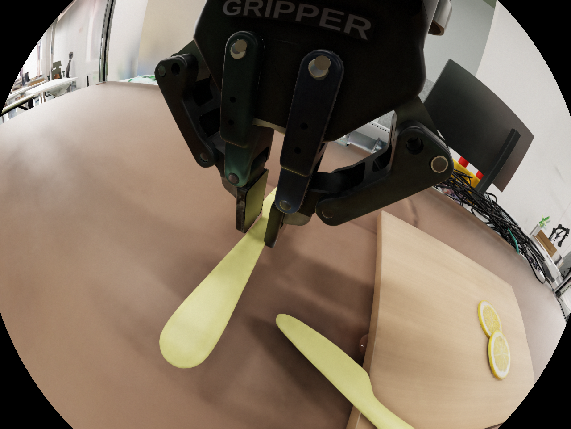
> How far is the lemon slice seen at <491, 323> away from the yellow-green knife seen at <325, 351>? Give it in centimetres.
22.4
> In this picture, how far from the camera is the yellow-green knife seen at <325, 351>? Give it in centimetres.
10.0
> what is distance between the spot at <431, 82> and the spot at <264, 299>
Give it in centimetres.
120.5
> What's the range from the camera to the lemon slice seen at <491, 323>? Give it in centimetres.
13.0
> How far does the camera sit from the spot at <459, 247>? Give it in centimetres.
26.1
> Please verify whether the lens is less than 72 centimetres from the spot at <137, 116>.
yes
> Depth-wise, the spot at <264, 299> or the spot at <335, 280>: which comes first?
spot at <264, 299>
